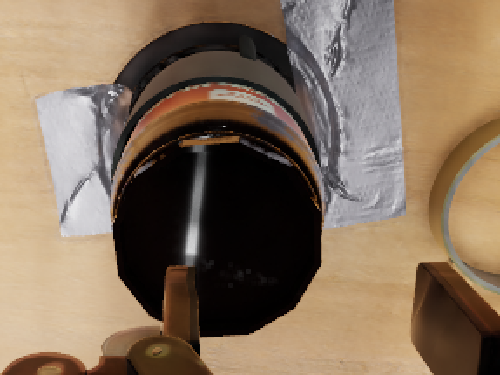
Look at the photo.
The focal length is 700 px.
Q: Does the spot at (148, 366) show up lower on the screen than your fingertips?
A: yes
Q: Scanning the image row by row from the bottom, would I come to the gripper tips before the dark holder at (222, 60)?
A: yes
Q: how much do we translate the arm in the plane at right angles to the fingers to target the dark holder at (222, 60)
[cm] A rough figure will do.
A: left: 1 cm and up: 4 cm
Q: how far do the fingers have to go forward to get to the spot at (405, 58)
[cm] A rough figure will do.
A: around 16 cm
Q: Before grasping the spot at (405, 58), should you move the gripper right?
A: yes
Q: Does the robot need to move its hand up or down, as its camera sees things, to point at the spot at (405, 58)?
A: up
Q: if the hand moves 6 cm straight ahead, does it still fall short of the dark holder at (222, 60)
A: yes
